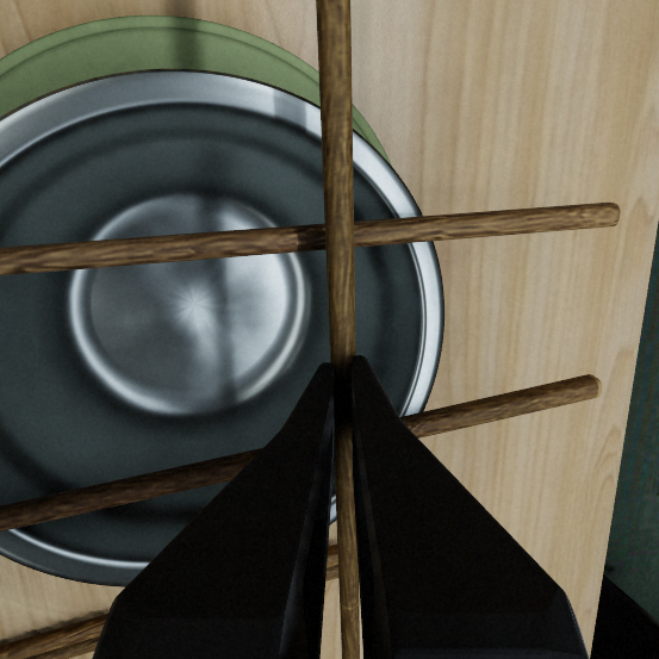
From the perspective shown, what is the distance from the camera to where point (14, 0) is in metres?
0.139

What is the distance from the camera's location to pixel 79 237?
15.7 cm

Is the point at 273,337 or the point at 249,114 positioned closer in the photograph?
the point at 249,114

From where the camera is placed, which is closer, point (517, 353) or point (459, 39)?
point (459, 39)

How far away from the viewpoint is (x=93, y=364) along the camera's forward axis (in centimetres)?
17.4

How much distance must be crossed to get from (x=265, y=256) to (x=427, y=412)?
0.075m

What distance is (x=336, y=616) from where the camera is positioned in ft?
0.843

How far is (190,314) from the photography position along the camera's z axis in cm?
17.8

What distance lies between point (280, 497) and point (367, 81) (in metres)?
0.149

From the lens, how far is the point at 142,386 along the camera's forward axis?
182 mm

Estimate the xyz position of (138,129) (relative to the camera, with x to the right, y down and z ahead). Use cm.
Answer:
(-4.5, -4.8, 12.2)

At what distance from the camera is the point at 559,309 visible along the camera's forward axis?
0.238 m

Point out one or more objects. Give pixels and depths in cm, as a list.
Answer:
- brown wooden chopstick (76, 259): 11.2 cm

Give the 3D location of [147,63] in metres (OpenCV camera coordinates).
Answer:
(-0.054, -0.080, 0.152)

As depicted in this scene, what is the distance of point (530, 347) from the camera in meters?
0.240

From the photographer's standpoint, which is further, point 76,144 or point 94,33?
point 94,33

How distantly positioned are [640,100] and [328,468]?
0.209 metres

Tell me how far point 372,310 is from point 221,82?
0.082 meters
